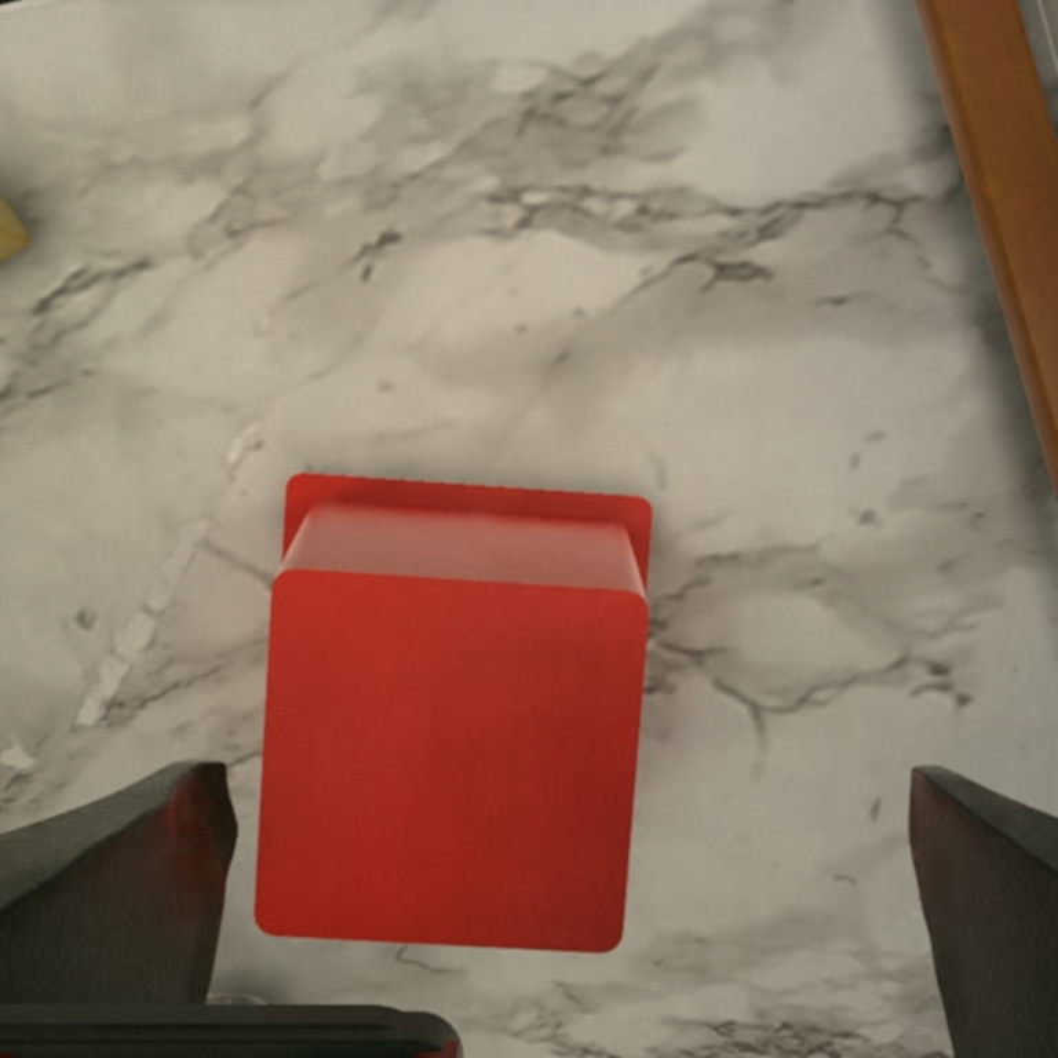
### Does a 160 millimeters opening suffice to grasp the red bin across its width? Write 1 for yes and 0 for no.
1

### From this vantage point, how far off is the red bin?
roughly 218 millimeters

